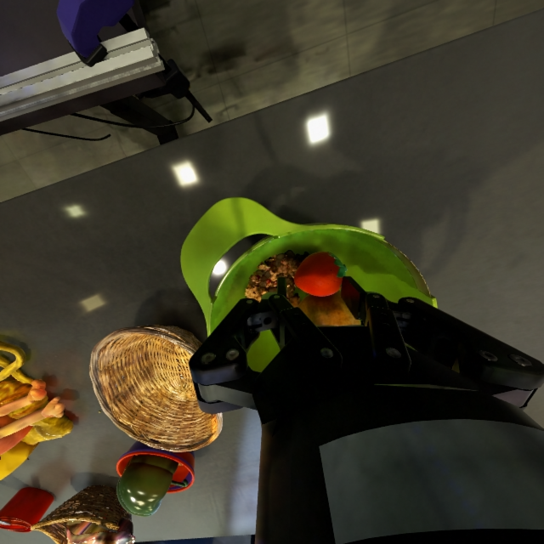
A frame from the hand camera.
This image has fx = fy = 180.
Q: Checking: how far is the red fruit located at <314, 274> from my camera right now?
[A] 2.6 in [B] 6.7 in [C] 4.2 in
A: [B] 6.7 in
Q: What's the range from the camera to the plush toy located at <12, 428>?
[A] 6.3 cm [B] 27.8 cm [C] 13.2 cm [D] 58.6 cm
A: [B] 27.8 cm
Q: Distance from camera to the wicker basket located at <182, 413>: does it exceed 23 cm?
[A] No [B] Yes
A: [B] Yes
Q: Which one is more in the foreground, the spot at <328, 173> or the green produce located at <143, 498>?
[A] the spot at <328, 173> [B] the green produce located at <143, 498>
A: [A] the spot at <328, 173>
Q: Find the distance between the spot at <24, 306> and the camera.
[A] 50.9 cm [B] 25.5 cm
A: [B] 25.5 cm
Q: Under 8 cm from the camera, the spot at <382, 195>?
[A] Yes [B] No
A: [B] No
